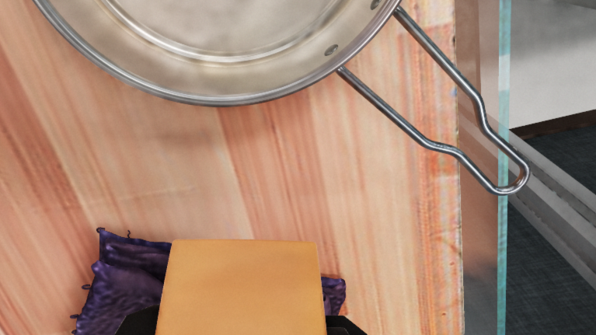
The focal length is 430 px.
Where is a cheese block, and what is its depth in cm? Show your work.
Pixel: (280, 330)
Edges: (159, 310), (324, 313)
Size in pixels = √((324 - 159)² + (313 - 310)²) = 165 px
Real size ≈ 3.8 cm
Distance from the camera = focal length · real size / size in pixels = 430 · 3.8 / 165 = 9.9 cm
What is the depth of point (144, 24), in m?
0.133
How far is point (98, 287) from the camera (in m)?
0.160
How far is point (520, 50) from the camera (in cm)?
51.6
